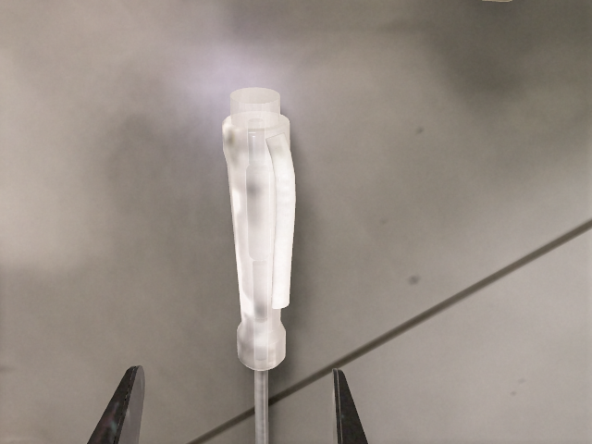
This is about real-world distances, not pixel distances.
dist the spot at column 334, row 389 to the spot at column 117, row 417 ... 3.6 cm
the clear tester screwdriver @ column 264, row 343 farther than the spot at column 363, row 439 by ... 6.2 cm
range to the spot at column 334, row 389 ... 11.7 cm
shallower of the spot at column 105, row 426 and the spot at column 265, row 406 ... the spot at column 105, row 426
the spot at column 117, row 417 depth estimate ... 11.2 cm
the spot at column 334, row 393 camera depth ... 11.7 cm
